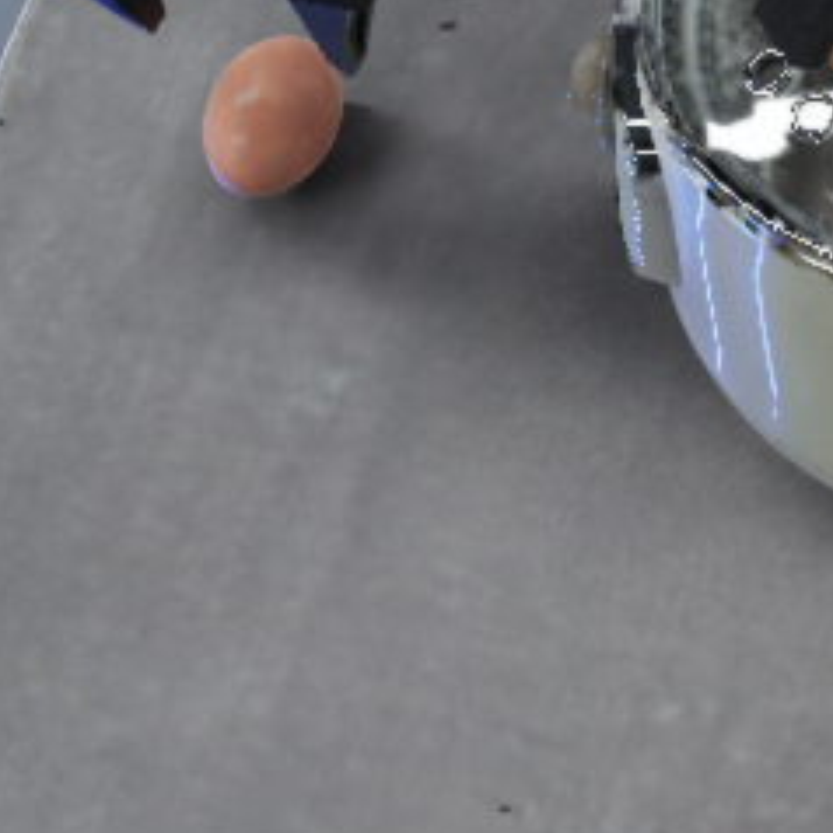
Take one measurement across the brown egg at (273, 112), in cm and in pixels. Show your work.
Physical size ≈ 5.0 cm
Edge pixels: (273, 39), (273, 192)
Apparent size = 192 - 39 = 153 px
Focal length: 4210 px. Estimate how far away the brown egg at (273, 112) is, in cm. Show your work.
Depth = focal length · physical size / apparent size = 4210 · 5.0 / 153 = 137.6 cm
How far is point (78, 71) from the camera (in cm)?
142.4
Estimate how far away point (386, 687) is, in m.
1.24
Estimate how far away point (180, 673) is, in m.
1.26
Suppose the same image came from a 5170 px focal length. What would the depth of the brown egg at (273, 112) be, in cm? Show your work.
Depth = focal length · physical size / apparent size = 5170 · 5.0 / 153 = 169.0 cm
